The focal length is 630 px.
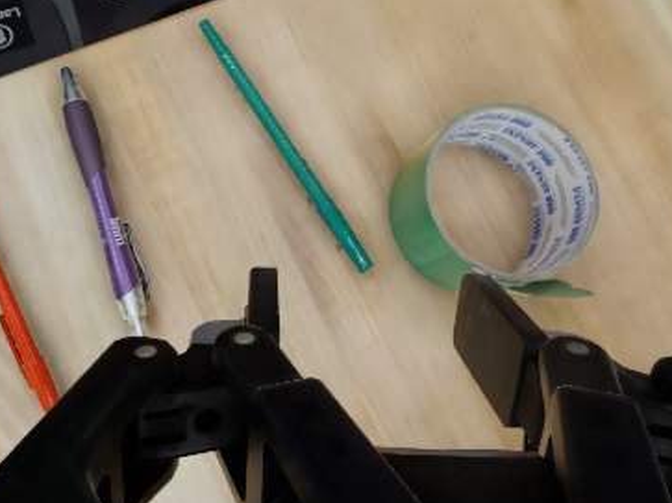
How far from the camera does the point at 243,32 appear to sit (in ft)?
1.080

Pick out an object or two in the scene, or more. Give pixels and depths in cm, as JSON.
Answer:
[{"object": "purple pen", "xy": [100, 196], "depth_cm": 28.2}, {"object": "green tape", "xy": [565, 215], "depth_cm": 32.4}, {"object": "green writing utensil", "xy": [310, 185], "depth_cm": 31.3}, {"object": "red-orange pen", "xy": [17, 324], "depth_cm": 26.6}]

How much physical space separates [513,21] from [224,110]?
17.4cm

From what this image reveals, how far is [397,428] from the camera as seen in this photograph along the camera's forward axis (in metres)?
0.311

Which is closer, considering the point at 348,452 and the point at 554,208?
the point at 348,452

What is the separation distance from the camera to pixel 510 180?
1.153 ft

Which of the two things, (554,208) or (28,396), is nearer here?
(28,396)

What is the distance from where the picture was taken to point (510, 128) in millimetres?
322

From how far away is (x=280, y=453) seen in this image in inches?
3.54

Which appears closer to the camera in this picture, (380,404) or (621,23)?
(380,404)

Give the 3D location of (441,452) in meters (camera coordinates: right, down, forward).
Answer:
(0.016, 0.031, 0.101)

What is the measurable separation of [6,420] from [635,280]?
322 millimetres

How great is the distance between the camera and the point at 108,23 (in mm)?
772

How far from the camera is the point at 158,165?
0.999ft

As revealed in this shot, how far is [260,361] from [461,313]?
7.4 centimetres

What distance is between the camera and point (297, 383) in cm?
10.0

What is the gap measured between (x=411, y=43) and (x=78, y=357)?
0.786ft

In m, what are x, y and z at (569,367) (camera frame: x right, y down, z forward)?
(0.042, 0.021, 0.123)
